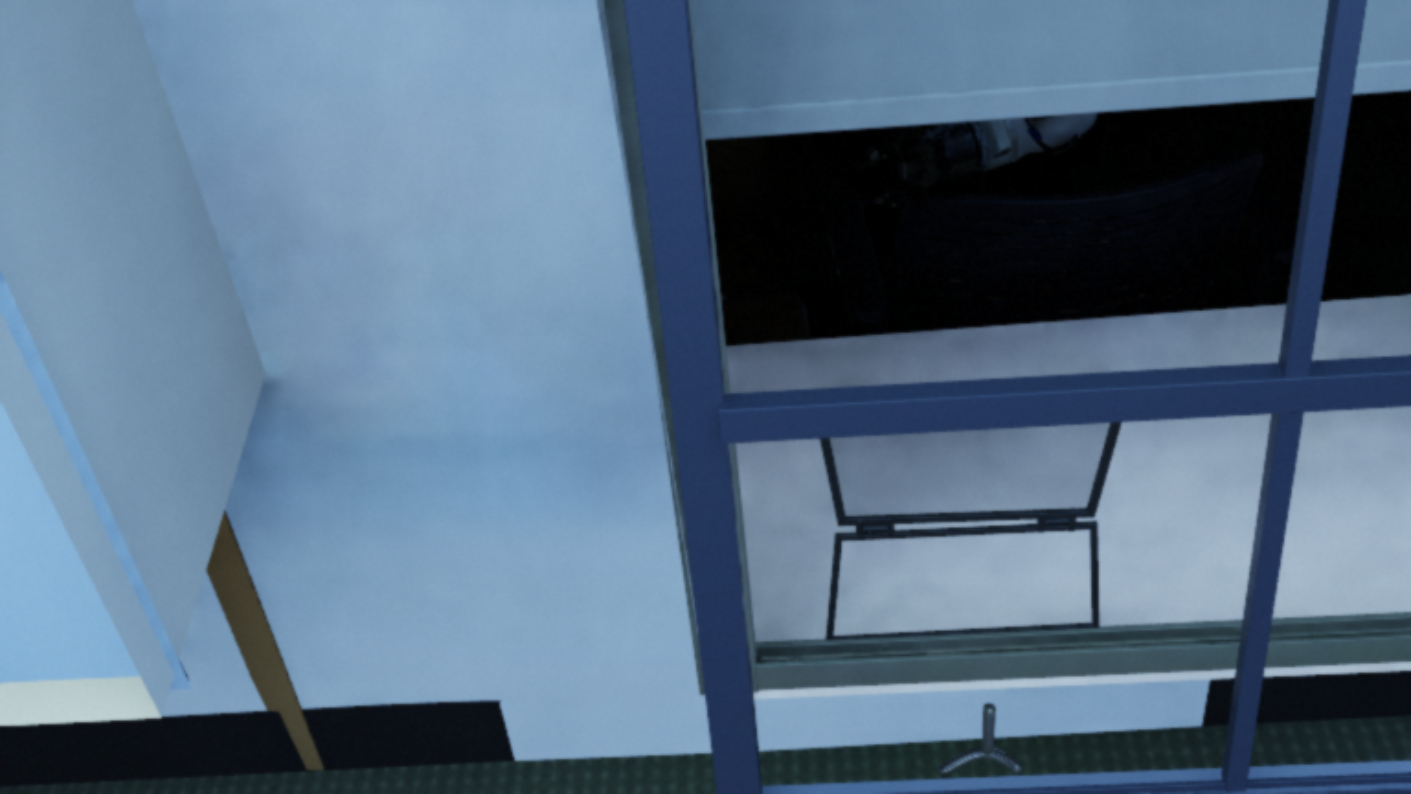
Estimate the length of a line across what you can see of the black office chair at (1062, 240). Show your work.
Physical size ≈ 58.8 cm
Edge pixels: (838, 271), (1286, 211)
Apparent size = √((1286 - 838)² + (271 - 211)²) = 452 px
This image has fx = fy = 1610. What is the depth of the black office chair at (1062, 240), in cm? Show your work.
Distance from the camera = focal length · physical size / apparent size = 1610 · 58.8 / 452 = 209.4 cm
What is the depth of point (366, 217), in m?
1.767
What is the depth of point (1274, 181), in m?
3.366
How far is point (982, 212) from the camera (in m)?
1.893
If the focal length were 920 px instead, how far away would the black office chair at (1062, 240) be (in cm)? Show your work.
Distance from the camera = focal length · physical size / apparent size = 920 · 58.8 / 452 = 119.7 cm
